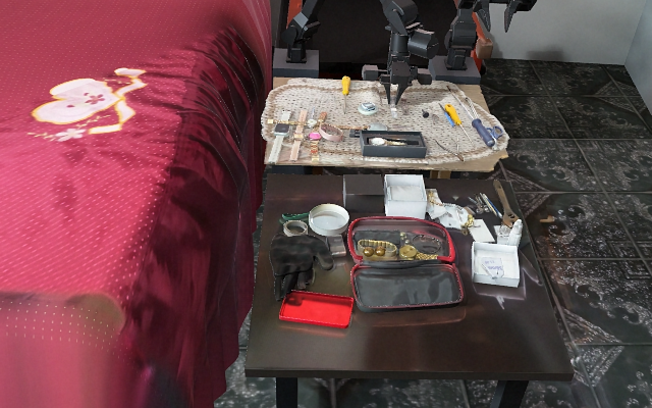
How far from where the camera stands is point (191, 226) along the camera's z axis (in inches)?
55.59

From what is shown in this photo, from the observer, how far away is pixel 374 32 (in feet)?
8.852

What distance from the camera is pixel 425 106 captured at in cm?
190.9

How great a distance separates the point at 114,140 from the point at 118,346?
527 mm

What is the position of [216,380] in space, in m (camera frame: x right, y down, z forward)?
(-0.272, 0.439, 1.677)

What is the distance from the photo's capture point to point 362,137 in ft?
5.568

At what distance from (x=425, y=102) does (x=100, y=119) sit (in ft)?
2.923

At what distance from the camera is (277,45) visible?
8.483 feet

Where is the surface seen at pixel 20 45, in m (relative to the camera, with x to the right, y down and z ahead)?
(-0.840, -0.436, 1.859)

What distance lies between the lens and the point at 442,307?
1.386m

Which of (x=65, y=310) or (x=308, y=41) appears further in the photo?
(x=308, y=41)

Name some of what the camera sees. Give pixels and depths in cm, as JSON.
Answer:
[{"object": "crumpled white packaging", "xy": [455, 212], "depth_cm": 162.0}, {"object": "black glove", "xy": [288, 259], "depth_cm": 146.1}, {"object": "board", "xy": [488, 163], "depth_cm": 170.0}, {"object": "gold watch", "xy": [402, 252], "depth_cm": 149.2}]

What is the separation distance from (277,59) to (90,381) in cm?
124.5

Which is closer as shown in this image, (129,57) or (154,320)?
(154,320)

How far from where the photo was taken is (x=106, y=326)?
44.19 inches

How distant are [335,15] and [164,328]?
6.158 feet

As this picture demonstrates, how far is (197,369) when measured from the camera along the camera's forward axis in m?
1.469

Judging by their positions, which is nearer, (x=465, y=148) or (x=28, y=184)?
(x=28, y=184)
